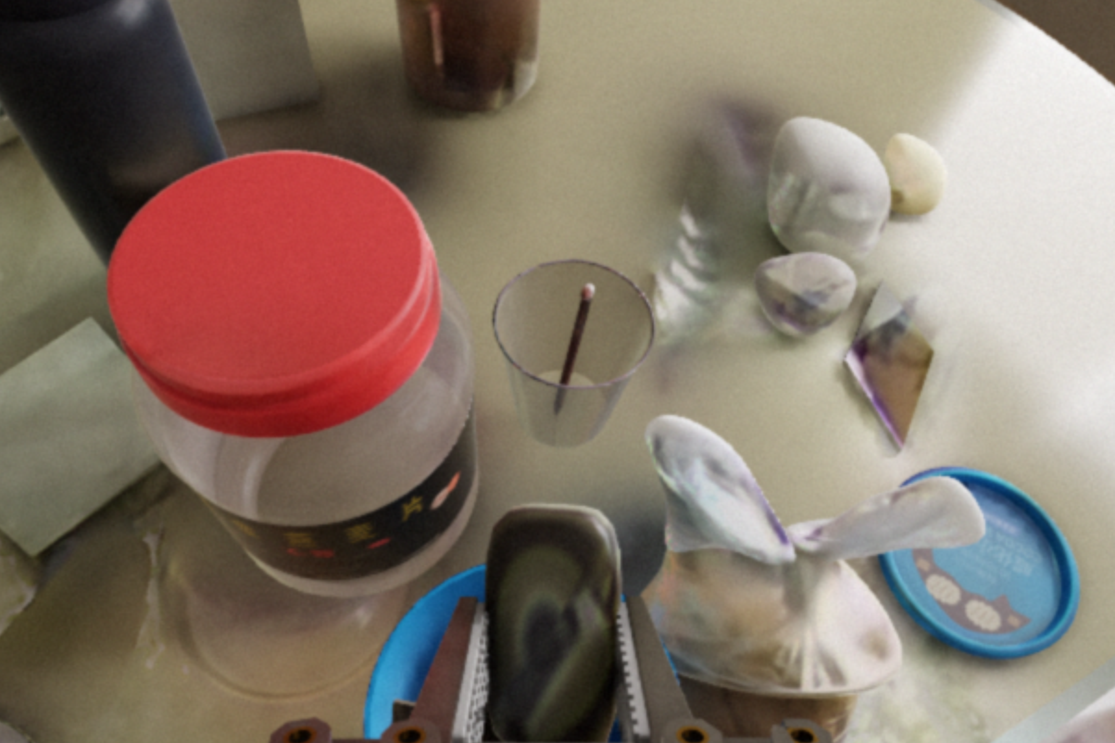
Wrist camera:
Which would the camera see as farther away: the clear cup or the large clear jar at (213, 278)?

clear cup

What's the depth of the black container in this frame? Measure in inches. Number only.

14.2

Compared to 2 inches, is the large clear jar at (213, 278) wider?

Yes.

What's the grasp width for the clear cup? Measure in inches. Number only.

3.3

